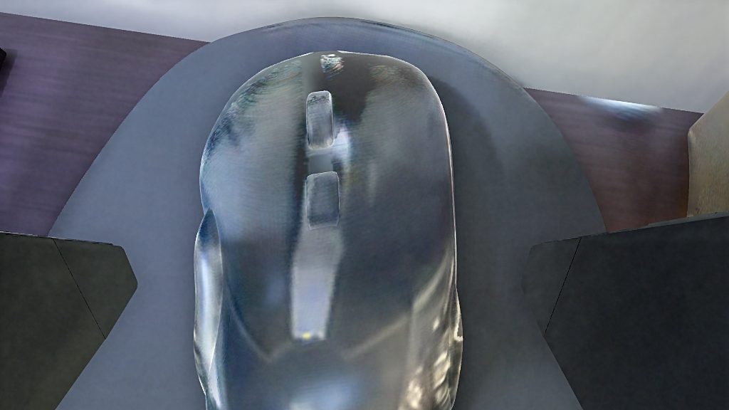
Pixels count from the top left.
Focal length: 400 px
Is the fingertip distance to the spot at pixel (94, 201) shorter than 3.8 centimetres?
Answer: No
How far apart sideways are the gripper tips and the spot at pixel (501, 286), and in what direction? Reply in plain English.
Answer: Probably 4.9 centimetres to the right.
Give the along-axis distance from the fingertip plane to the spot at pixel (501, 286). Reply in plain English.
Answer: The spot at pixel (501, 286): 2.1 centimetres.
How far are the gripper fingertips from the spot at pixel (327, 35)? Reply in plain English.
Answer: Around 8.8 centimetres to the spot at pixel (327, 35).
